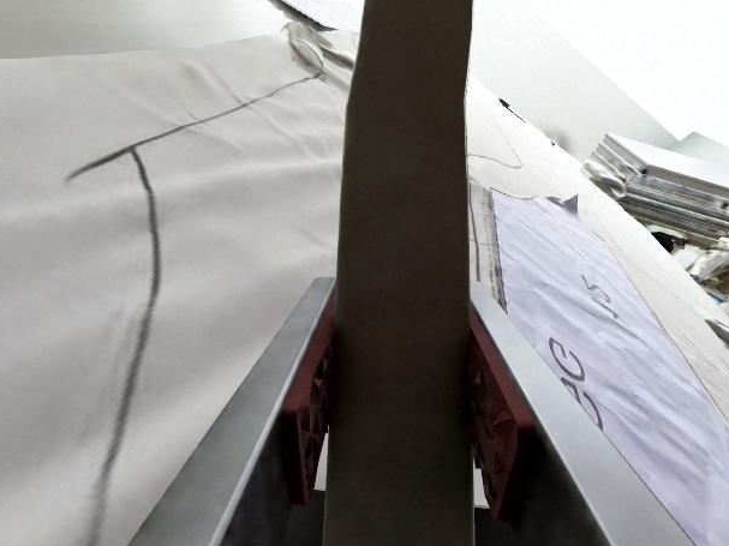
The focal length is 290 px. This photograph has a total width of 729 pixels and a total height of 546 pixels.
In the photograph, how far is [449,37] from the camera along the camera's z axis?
60 mm

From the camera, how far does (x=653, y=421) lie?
274 millimetres

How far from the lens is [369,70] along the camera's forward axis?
0.201 feet

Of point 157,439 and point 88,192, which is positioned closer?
point 157,439

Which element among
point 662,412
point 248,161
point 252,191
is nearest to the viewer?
point 252,191

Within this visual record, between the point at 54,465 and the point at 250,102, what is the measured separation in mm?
292

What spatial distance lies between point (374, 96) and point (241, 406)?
0.196 ft

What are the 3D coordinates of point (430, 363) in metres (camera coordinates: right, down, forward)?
(0.011, 0.015, 0.050)

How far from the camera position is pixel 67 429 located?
0.318 ft

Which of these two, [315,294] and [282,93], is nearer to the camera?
[315,294]

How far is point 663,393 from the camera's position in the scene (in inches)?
12.79

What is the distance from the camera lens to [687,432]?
0.969 feet

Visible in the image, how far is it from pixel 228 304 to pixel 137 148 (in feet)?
0.397

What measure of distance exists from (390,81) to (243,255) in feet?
0.443

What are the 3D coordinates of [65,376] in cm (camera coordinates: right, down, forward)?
(-10.2, 3.5, 10.2)

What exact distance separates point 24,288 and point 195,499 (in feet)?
0.473

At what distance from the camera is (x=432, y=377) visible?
50 millimetres

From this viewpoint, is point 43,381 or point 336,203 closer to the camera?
point 43,381

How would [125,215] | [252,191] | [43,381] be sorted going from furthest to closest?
[252,191] > [125,215] > [43,381]

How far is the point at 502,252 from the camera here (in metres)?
0.338

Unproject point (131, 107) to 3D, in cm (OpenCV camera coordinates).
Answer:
(-15.6, -11.1, 19.7)

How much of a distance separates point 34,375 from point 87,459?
33 millimetres

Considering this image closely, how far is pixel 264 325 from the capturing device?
0.151 m
